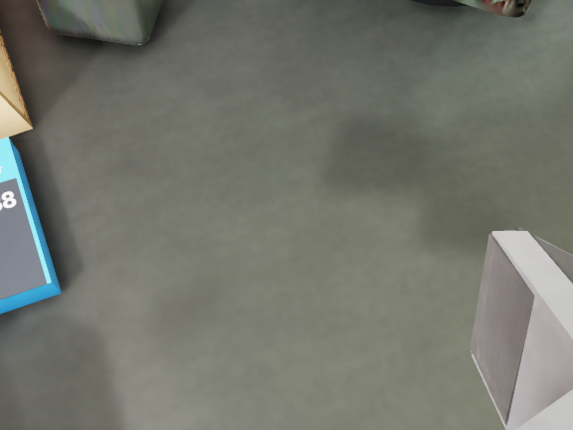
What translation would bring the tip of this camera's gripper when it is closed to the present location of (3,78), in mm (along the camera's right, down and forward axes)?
(-135, -78, 180)

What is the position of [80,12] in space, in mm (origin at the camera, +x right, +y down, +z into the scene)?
(-115, -113, 324)

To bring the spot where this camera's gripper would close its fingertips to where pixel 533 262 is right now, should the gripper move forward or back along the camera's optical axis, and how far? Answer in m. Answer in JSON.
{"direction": "back", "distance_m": 0.036}

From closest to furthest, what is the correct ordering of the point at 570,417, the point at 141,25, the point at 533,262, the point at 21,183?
the point at 570,417
the point at 533,262
the point at 21,183
the point at 141,25

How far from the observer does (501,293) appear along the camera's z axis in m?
0.10

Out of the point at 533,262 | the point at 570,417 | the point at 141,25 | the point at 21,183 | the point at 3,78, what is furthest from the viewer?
the point at 141,25

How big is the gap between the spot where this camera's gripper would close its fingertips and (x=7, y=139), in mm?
216

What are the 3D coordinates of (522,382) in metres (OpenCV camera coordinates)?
(0.036, 0.026, 0.089)

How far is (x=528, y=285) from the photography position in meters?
0.09

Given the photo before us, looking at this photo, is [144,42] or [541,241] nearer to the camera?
[541,241]

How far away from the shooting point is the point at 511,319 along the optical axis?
0.305 feet

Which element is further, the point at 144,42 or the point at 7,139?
the point at 144,42

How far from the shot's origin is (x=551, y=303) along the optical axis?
0.267 feet

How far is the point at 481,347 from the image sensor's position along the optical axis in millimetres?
107

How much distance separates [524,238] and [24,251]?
0.23 meters

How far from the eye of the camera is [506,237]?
10.0 centimetres

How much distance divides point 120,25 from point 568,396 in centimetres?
31.7

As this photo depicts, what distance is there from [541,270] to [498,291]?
0.034 feet

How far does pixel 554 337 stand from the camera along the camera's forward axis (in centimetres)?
7.9

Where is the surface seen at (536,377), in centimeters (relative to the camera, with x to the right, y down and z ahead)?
(3.6, 2.3, 8.4)

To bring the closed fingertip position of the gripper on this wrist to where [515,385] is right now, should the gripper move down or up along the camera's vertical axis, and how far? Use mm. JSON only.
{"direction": "down", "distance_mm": 22}

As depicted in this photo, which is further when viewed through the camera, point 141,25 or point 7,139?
point 141,25

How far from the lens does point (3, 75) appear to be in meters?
0.31

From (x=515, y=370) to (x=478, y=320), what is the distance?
0.057ft

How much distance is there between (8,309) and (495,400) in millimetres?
236

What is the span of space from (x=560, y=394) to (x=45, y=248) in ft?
0.83

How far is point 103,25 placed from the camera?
0.33m
